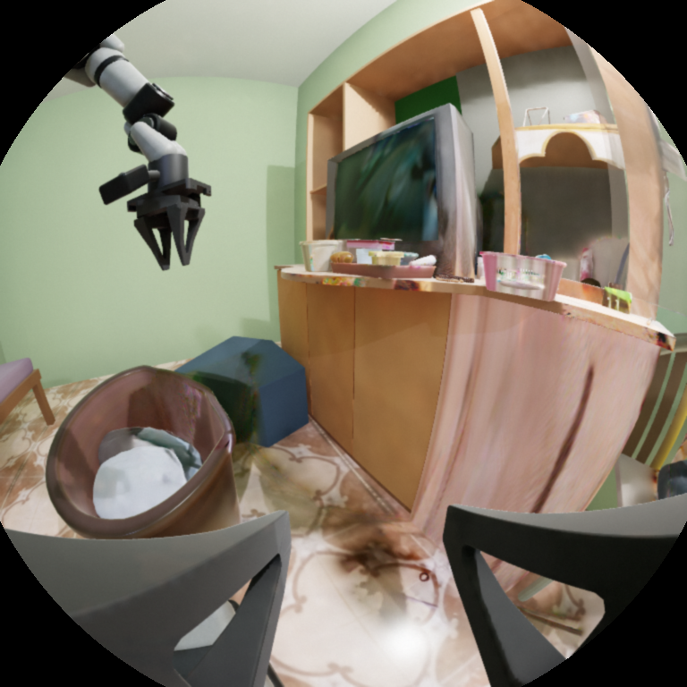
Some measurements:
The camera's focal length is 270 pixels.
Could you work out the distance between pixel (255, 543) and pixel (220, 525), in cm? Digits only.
75.2

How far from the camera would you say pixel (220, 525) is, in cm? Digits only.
54.9

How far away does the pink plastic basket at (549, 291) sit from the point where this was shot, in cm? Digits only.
30.9

